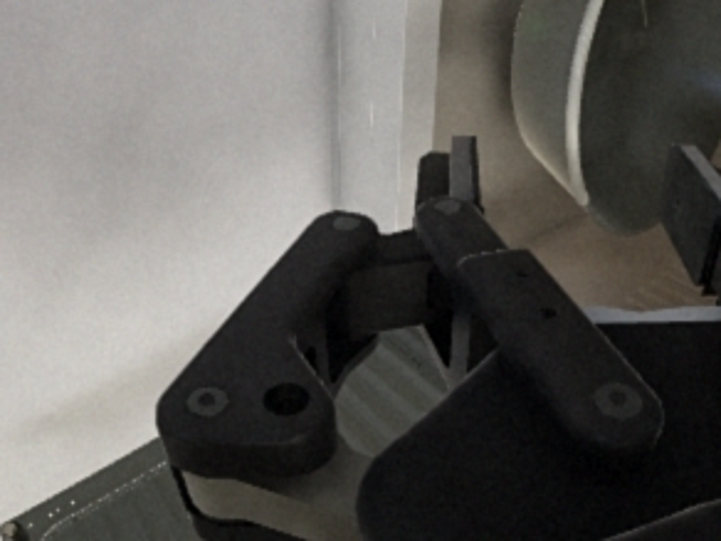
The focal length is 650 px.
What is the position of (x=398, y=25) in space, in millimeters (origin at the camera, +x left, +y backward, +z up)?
(-13, -221, 87)

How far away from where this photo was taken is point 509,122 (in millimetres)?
331

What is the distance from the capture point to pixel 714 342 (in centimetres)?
8.7

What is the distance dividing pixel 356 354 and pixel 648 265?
0.297 meters

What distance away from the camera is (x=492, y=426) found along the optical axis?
7.8 centimetres

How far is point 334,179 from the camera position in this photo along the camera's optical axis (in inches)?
11.40

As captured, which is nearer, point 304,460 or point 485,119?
point 304,460

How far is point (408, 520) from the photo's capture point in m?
0.067

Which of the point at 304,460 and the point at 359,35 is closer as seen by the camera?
the point at 304,460

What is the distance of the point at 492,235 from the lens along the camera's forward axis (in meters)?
0.110

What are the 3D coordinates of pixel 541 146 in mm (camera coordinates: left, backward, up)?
(-81, -279, 54)

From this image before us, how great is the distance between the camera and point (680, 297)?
0.333 m

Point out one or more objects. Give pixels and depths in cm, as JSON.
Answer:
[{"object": "bowl", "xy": [635, 62], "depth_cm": 34.8}]

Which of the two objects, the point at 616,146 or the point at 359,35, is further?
the point at 616,146

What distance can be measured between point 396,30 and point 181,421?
18.2 centimetres

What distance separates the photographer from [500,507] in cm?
6.8

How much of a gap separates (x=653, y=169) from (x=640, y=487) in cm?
31.6
